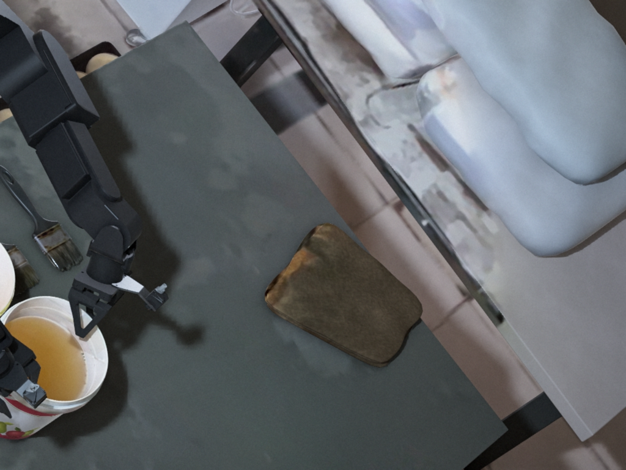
Taking 20 feet as the threshold, is the surface at (200,409) beyond it from the camera? (Y/N)
N
What's the distance from my viewpoint to the surface at (294,388), in feet?
12
Would the brown rounded slab located at (373,317) be more than 6 feet from the camera in this shot? (Y/N)
Y
distance camera the grey handled brush located at (54,250)
[feet]
11
Can you tell how far the surface at (247,122) is from the camera, in feet?
12
checking depth order, the surface at (233,89) or the surface at (58,387) nearer the camera?
surface at (58,387)
